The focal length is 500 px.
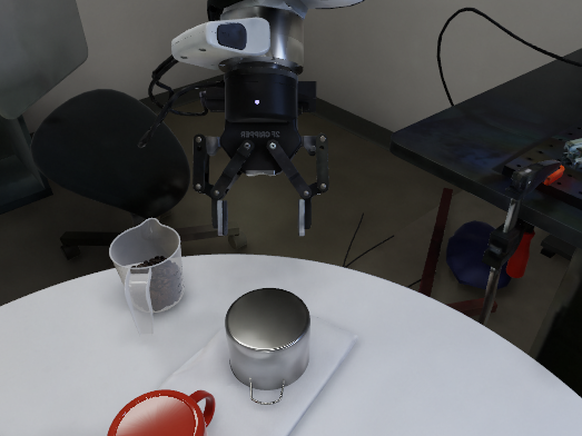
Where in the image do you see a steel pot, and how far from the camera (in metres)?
(263,353), 0.485 metres

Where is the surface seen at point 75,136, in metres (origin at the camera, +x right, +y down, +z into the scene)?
(-0.651, -0.245, 1.522)

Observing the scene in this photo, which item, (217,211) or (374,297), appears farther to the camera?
(374,297)

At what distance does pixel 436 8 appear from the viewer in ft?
6.31

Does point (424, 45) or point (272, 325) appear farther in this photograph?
point (424, 45)

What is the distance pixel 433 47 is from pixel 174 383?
6.025 feet

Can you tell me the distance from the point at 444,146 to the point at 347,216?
52.46 inches

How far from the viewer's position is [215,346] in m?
0.57

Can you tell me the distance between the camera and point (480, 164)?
2.056 ft

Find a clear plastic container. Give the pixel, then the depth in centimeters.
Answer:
[149,235], 63.6 centimeters

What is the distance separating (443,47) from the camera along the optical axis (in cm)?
196.6

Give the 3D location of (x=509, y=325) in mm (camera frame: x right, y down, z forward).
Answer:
(681, 336, 1531)

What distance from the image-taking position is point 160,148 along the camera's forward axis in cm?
145.7

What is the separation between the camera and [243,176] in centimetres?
224.3

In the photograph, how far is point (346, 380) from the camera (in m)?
0.54

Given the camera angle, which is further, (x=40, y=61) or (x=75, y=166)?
(x=40, y=61)

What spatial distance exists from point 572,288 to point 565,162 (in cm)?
16.4

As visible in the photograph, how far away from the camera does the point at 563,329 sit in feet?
2.19

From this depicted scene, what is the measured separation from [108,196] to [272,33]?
37.45 inches
